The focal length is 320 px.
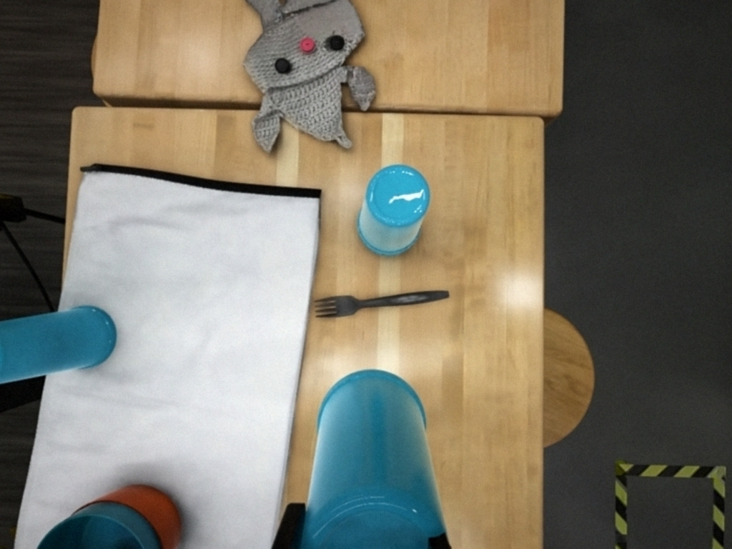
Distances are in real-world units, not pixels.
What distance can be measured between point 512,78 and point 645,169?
147.8cm

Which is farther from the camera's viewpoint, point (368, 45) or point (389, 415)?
point (368, 45)

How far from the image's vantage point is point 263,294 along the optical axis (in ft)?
1.27

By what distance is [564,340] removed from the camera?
72.7 cm

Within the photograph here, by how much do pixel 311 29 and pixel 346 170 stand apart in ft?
0.59

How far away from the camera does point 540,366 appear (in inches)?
15.27

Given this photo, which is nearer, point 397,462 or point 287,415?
point 397,462

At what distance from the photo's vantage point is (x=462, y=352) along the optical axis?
38.8cm

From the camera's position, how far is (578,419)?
0.72 metres

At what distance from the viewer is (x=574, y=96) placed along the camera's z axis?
1419 mm

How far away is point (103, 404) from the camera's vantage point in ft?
1.25

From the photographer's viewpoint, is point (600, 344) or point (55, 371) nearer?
point (55, 371)

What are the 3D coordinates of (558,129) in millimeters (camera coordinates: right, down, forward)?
(861, -647, 1416)

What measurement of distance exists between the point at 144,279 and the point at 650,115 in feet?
6.53

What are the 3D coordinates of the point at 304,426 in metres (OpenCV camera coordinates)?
(-0.075, 0.184, 0.385)

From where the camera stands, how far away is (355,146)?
399 mm

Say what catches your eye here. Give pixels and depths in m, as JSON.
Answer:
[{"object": "blue cup", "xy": [392, 491], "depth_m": 0.110}, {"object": "black fork", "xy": [349, 304], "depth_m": 0.389}, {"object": "gray crocheted animal", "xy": [299, 40], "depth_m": 0.392}, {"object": "orange bowl", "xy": [164, 524], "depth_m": 0.343}]

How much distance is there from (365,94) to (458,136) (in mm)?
127
